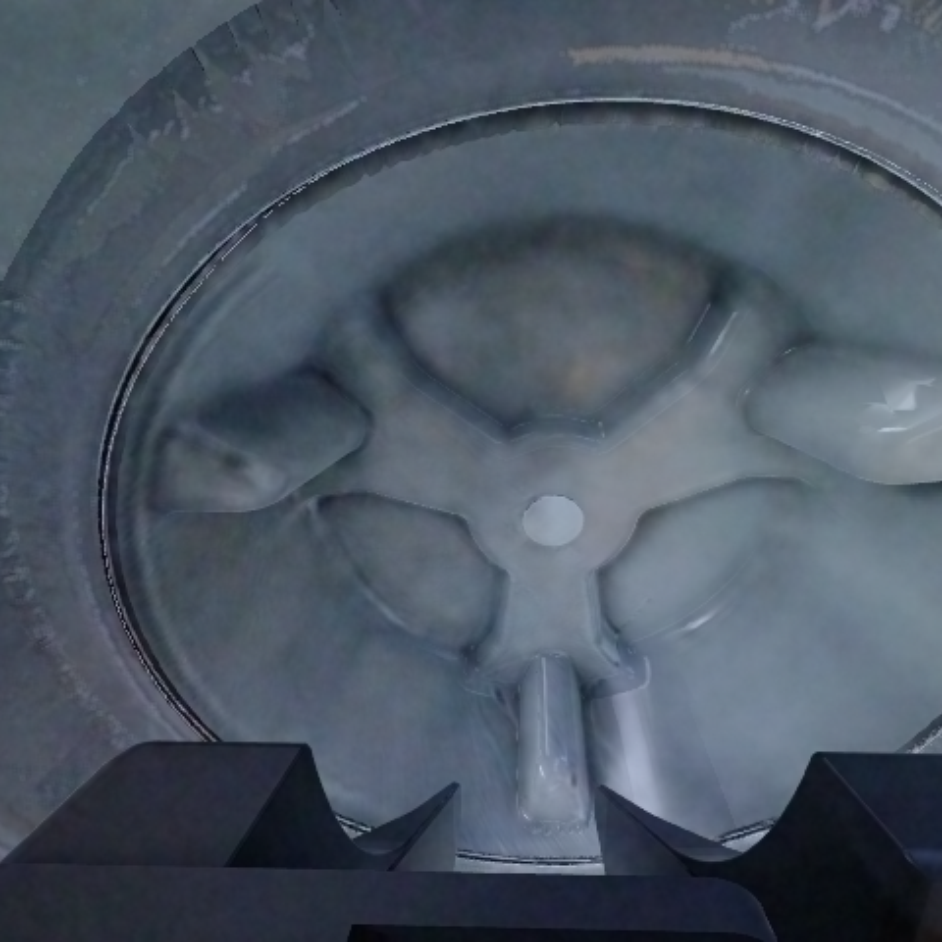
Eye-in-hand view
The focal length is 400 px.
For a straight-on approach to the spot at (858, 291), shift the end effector 8.0 centimeters to the right and 15.0 centimeters up.
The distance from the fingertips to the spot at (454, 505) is 10.3 centimeters.
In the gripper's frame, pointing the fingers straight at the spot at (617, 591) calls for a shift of 5.0 centimeters to the right and 2.0 centimeters up.
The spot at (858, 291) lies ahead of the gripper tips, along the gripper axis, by 0.7 centimeters.
